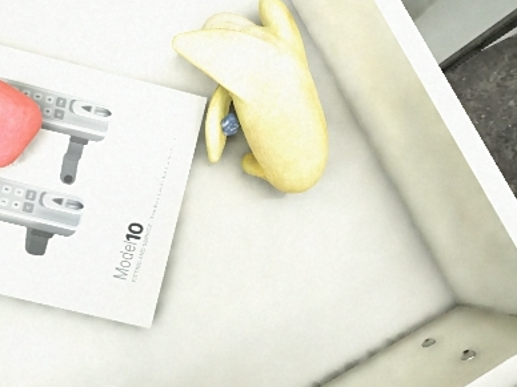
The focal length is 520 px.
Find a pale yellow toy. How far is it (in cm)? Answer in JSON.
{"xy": [268, 53], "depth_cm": 30.6}
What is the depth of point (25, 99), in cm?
30.5
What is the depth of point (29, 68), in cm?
34.3
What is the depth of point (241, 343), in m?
0.33
